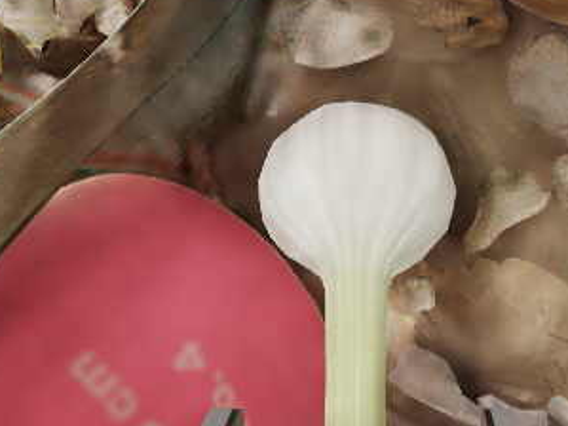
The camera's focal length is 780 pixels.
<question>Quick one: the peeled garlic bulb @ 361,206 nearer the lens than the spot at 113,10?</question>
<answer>Yes</answer>
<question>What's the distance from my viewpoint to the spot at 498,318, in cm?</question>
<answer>~25.3 centimeters</answer>
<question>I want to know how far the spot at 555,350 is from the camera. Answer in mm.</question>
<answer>~248 millimeters</answer>
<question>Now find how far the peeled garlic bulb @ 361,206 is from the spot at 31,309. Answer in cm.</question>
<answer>~10.6 centimeters</answer>
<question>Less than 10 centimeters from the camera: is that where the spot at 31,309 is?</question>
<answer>No</answer>
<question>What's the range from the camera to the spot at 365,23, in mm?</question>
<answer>~247 millimeters</answer>
